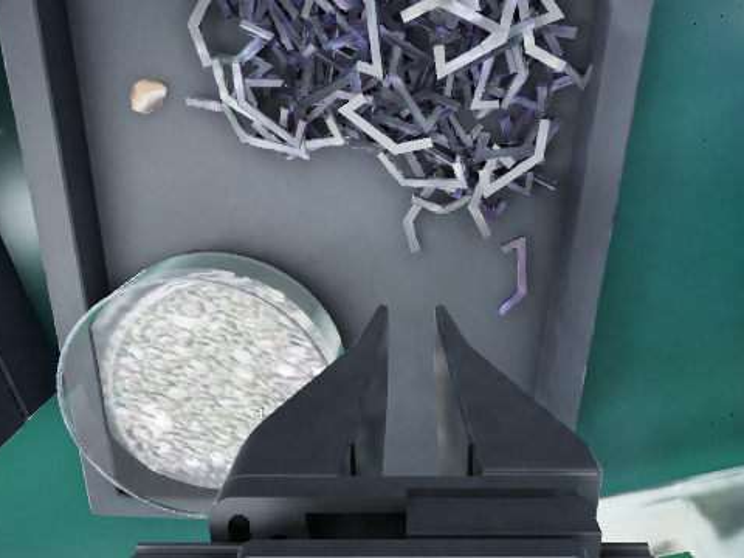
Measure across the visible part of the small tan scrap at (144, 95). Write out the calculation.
Physical span ≈ 1.6 cm
Edge pixels: (131, 109), (161, 80)
Span in pixels = sqrt((161 - 131)^2 + (109 - 80)^2) = 42 px
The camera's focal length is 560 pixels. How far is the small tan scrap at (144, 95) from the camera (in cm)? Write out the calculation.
Distance from the camera = focal length * physical span / span in pixels = 560 * 1.6 / 42 = 21.3 cm
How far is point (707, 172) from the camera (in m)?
0.24
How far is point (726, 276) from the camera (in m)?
0.26
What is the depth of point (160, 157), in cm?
22.3
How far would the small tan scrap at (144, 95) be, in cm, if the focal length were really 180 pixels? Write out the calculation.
Distance from the camera = focal length * physical span / span in pixels = 180 * 1.6 / 42 = 6.9 cm
